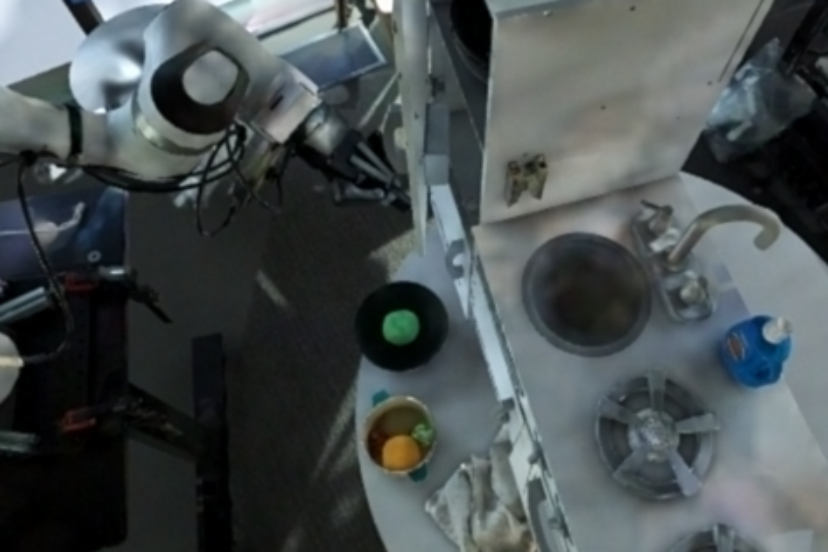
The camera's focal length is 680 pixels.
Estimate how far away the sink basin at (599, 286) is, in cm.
85.9
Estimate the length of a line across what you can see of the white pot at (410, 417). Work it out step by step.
True size: about 12.7 cm
Opposite edges: (388, 474), (411, 397)
Apparent size = sqrt((411 - 388)^2 + (474 - 397)^2) = 80 px
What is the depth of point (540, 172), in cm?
77.6
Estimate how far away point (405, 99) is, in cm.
64.4
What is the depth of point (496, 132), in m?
0.710
